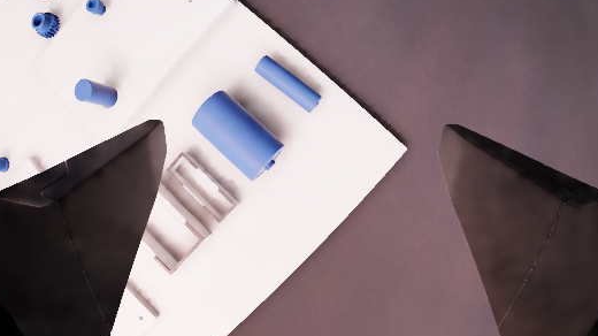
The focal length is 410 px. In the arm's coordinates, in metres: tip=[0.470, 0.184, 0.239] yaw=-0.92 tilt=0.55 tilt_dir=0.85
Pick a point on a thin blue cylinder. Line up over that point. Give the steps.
Thin blue cylinder: pixel (276, 73)
Where the gripper would land: (318, 148)
Offset right in the image ≈ -0.029 m
Offset up in the image ≈ 0.051 m
Image right, in the arm's axes = (cos(yaw), sin(yaw)) = (cos(-0.92), sin(-0.92)) = (0.606, -0.796)
Image up, in the arm's axes = (-sin(yaw), cos(yaw)) = (0.796, 0.606)
Move = offset right * image right + offset up * image up = -0.029 * (0.606, -0.796) + 0.051 * (0.796, 0.606) = (0.023, 0.054) m
Goal = tip + move = (0.470, 0.184) + (0.023, 0.054) = (0.493, 0.238) m
Length of the move = sqrt(0.023^2 + 0.054^2) = 0.059 m
Lined up before moving (within 0.02 m)? 0.059 >= 0.02, so no
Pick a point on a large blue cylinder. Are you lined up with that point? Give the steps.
Large blue cylinder: pixel (242, 150)
Where the gripper would land: (318, 148)
Offset right in the image ≈ -0.048 m
Offset up in the image ≈ -0.002 m
Image right, in the arm's axes = (cos(yaw), sin(yaw)) = (cos(-0.92), sin(-0.92)) = (0.606, -0.796)
Image up, in the arm's axes = (-sin(yaw), cos(yaw)) = (0.796, 0.606)
Move = offset right * image right + offset up * image up = -0.048 * (0.606, -0.796) + (-0.002) * (0.796, 0.606) = (-0.031, 0.037) m
Goal = tip + move = (0.470, 0.184) + (-0.031, 0.037) = (0.439, 0.221) m
Length of the move = sqrt((-0.031)^2 + 0.037^2) = 0.048 m
Lined up (within 0.02 m)? 0.048 >= 0.02, so no
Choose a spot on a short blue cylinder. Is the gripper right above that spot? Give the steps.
Short blue cylinder: pixel (97, 93)
Where the gripper would land: (318, 148)
Offset right in the image ≈ -0.152 m
Offset up in the image ≈ 0.034 m
Image right, in the arm's axes = (cos(yaw), sin(yaw)) = (cos(-0.92), sin(-0.92)) = (0.606, -0.796)
Image up, in the arm's axes = (-sin(yaw), cos(yaw)) = (0.796, 0.606)
Move = offset right * image right + offset up * image up = -0.152 * (0.606, -0.796) + 0.034 * (0.796, 0.606) = (-0.065, 0.142) m
Goal = tip + move = (0.470, 0.184) + (-0.065, 0.142) = (0.405, 0.326) m
Length of the move = sqrt((-0.065)^2 + 0.142^2) = 0.156 m
Lined up (within 0.02 m)? 0.156 >= 0.02, so no
